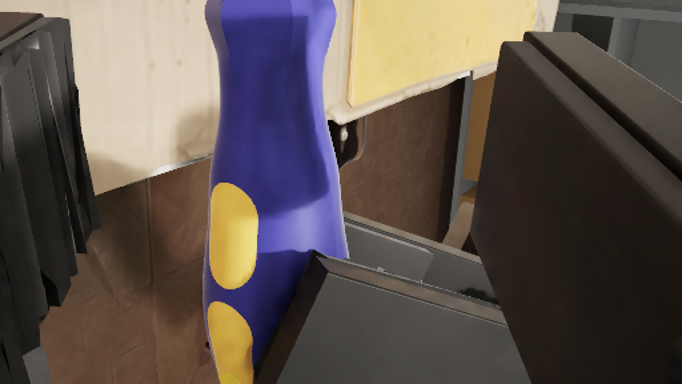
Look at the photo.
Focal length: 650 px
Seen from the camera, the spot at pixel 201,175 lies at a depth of 149 cm.
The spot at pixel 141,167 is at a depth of 24 cm.
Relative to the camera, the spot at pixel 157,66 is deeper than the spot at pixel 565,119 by 18 cm.
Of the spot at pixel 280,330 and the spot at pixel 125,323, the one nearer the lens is the spot at pixel 280,330.
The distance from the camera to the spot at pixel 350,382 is 11 cm.
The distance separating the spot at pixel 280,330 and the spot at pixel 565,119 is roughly 6 cm.
